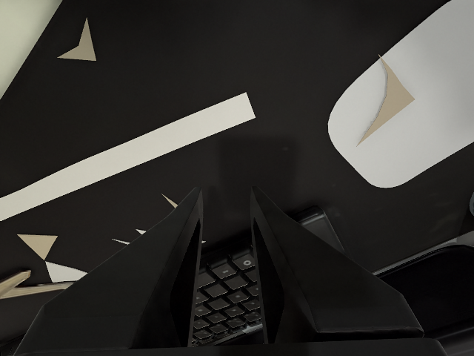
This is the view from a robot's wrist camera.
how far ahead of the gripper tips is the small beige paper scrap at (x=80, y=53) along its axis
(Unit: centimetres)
Estimated 2.7 centimetres.
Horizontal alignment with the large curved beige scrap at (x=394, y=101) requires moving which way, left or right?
I'm going with right.
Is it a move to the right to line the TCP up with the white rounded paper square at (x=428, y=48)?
Yes.
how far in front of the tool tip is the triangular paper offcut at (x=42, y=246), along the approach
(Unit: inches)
1.0 inches in the pointing direction.
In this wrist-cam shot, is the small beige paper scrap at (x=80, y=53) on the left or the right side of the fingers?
Left, as far as I can tell.
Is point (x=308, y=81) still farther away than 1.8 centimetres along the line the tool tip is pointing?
Yes.
